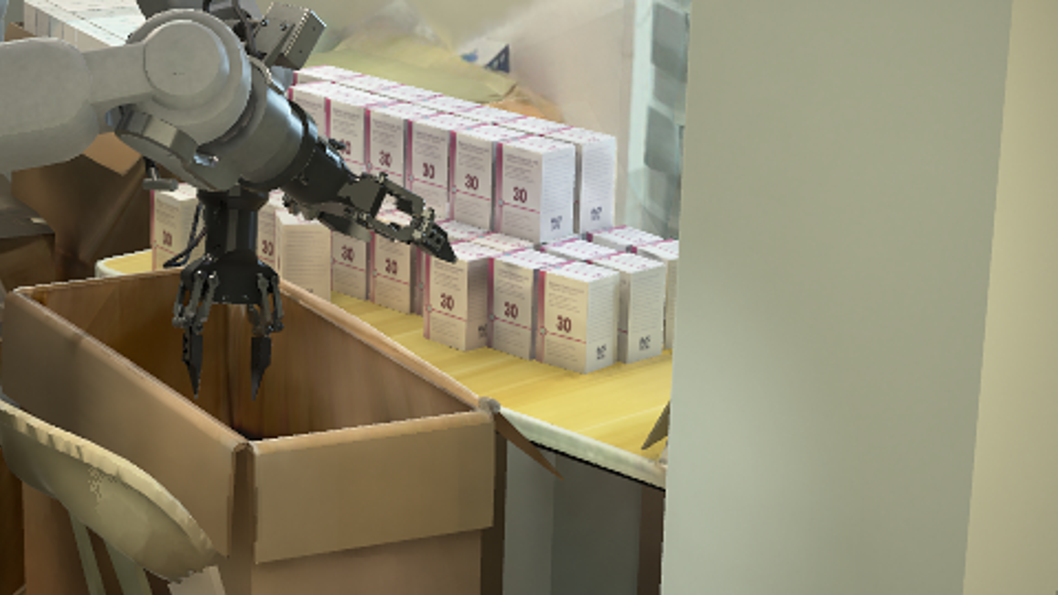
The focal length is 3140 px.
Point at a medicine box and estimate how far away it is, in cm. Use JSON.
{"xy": [463, 208], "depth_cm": 321.8}
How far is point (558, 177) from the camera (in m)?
3.150
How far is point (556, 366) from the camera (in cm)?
308.2
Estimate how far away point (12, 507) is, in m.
3.711
